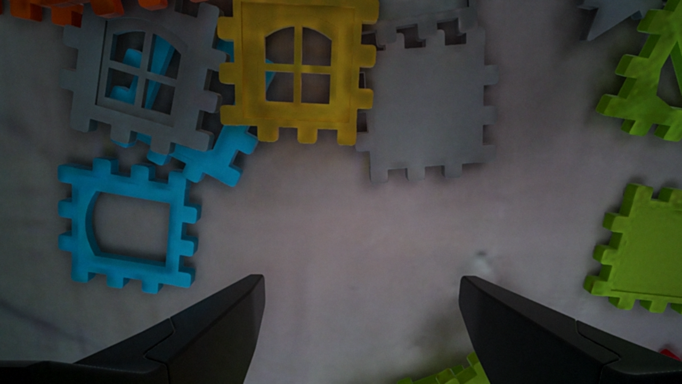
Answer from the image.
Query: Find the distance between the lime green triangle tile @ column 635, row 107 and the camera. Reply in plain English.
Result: Roughly 12.8 cm from the viewpoint.
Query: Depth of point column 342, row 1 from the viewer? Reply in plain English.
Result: Roughly 11.6 cm from the viewpoint.
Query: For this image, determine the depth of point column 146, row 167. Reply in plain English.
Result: 13.4 cm.
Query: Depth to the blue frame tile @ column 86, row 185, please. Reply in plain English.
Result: It's about 13.6 cm away.
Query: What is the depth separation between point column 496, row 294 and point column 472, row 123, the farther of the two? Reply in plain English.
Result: It's 4.2 cm farther away.
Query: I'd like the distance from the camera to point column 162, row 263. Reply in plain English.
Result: It's roughly 14.7 cm from the lens.
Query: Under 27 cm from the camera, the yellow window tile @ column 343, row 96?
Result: Yes
